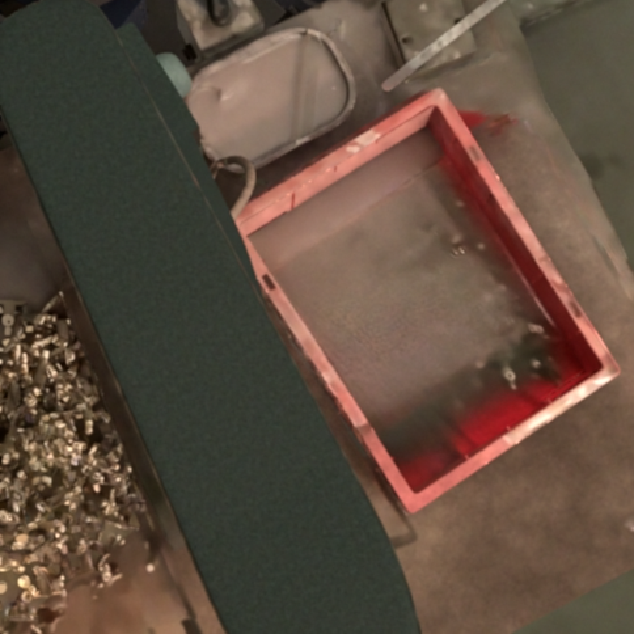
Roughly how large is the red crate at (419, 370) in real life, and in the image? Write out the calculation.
Physical size ≈ 40.5 cm
Opposite edges: (326, 151), (513, 445)
Size in pixels = sqrt((513 - 326)^2 + (445 - 151)^2) = 348 px
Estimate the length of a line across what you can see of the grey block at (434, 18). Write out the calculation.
Physical size ≈ 10.0 cm
Opposite edges: (387, 36), (463, 8)
Size in pixels = sqrt((463 - 387)^2 + (36 - 8)^2) = 81 px
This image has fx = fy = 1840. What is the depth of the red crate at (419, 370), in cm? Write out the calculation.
Distance = focal length * physical size / size in pixels = 1840 * 40.5 / 348 = 214.1 cm
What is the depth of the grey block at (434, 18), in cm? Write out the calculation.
Distance = focal length * physical size / size in pixels = 1840 * 10.0 / 81 = 227.2 cm
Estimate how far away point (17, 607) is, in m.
2.133
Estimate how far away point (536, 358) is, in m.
2.223
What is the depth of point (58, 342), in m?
2.185
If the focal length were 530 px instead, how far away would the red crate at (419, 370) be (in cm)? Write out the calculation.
Distance = focal length * physical size / size in pixels = 530 * 40.5 / 348 = 61.7 cm
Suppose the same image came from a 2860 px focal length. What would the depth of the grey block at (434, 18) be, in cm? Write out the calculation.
Distance = focal length * physical size / size in pixels = 2860 * 10.0 / 81 = 353.1 cm
